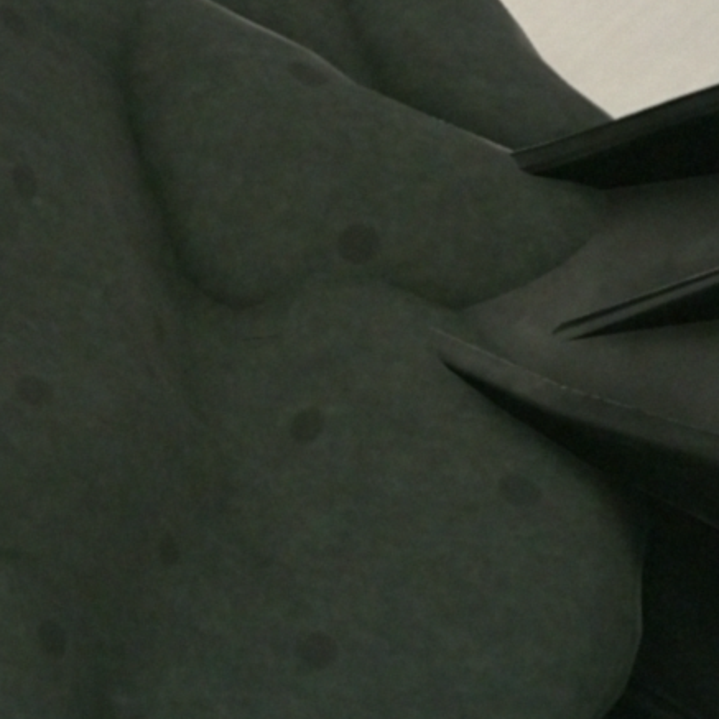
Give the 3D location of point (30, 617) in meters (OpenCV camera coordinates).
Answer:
(-0.033, 0.026, 0.449)

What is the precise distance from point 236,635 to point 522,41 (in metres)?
0.09

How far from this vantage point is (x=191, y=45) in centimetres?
50.0

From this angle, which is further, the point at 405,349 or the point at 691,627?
the point at 691,627

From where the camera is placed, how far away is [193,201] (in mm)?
496

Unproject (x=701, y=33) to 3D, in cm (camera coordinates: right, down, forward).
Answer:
(6.6, -6.3, 85.9)

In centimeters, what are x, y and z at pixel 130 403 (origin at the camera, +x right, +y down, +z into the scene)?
(-2.4, 0.5, 47.0)

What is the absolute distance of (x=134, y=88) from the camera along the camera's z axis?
0.50 metres

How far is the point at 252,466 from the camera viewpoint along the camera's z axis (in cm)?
48.3

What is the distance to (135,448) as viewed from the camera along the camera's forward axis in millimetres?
468

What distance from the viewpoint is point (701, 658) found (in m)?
0.52

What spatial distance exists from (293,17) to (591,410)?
0.211 feet

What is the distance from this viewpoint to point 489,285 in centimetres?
49.7

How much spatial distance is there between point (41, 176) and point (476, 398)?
53mm

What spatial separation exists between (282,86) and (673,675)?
3.26 inches

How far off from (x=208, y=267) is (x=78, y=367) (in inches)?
1.25

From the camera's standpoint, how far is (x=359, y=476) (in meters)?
0.48

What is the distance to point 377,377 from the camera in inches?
19.16

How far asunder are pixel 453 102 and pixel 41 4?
0.160 ft

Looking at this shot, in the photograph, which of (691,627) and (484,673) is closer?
(484,673)
